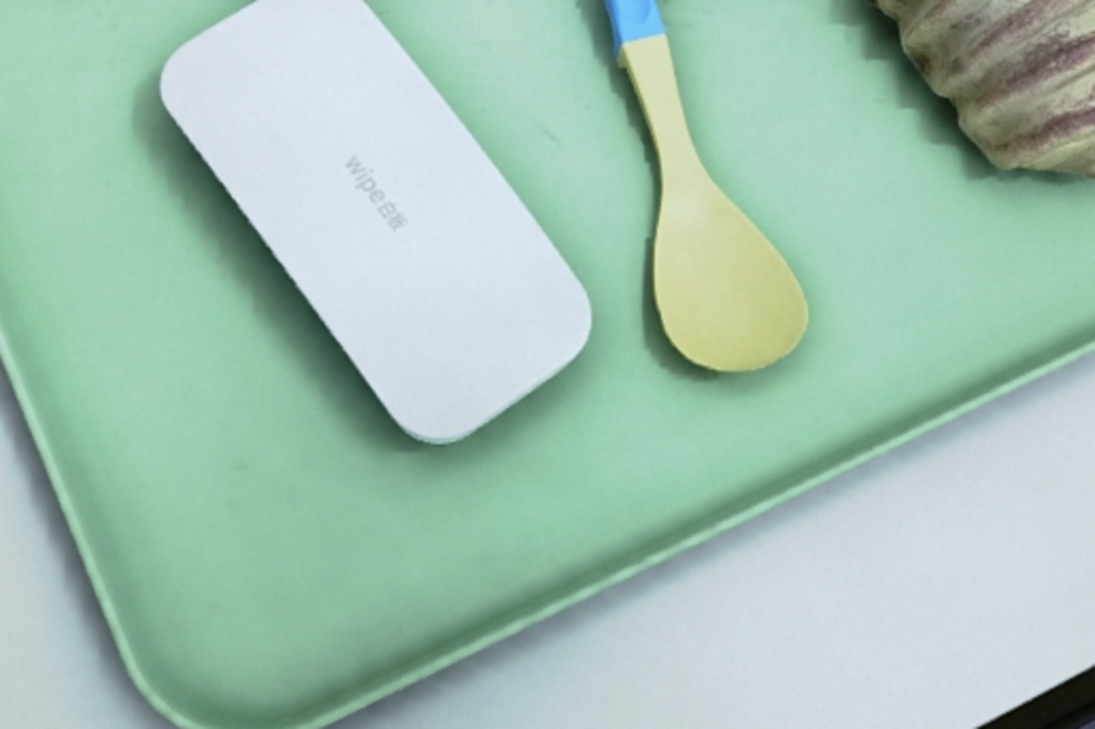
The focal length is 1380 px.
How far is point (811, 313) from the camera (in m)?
0.392
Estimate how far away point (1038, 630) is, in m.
0.381
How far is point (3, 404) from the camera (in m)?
0.364
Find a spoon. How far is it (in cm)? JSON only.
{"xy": [753, 324], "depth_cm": 38.2}
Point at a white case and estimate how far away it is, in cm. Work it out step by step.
Pixel: (343, 156)
Opposite edges: (238, 10), (521, 397)
Span in pixels = √((521 - 238)² + (397 - 10)²) = 479 px
Physical span ≈ 13.0 cm
Depth = focal length × physical span / span in pixels = 1380 × 13.0 / 479 = 37.5 cm
